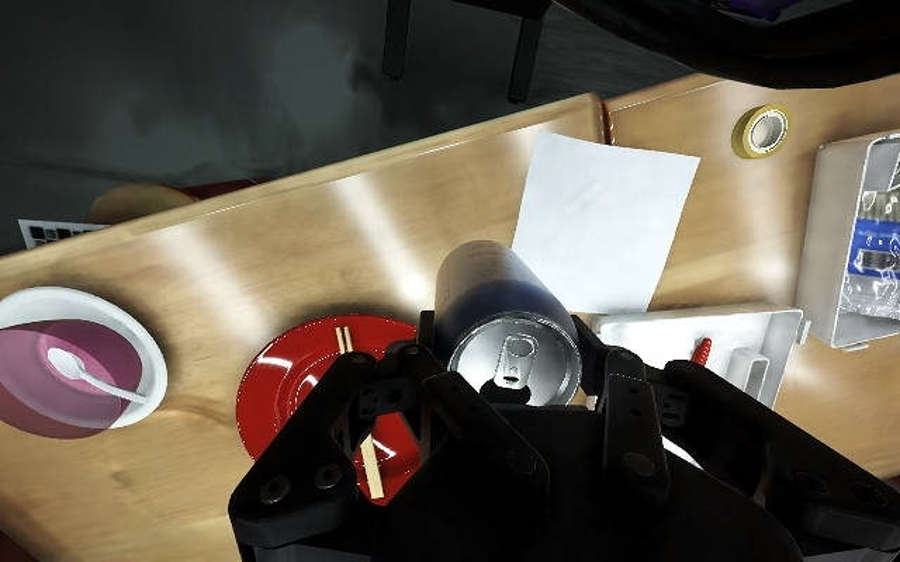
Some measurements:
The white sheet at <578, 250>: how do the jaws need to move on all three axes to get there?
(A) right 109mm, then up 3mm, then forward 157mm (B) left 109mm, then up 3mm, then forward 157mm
A
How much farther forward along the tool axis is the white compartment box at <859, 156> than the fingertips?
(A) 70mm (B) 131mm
B
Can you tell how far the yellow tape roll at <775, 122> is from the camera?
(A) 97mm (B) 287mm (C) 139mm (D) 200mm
B
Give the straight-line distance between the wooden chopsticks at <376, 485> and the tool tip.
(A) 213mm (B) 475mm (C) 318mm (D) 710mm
C
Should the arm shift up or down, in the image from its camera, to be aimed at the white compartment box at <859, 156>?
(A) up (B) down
A
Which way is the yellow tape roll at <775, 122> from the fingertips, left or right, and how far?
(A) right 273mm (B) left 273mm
A
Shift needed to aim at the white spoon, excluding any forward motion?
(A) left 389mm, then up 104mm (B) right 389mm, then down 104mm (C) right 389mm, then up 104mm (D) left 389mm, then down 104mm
D
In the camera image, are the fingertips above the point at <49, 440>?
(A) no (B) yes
B
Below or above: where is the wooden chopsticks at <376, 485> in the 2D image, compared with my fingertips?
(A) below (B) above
A
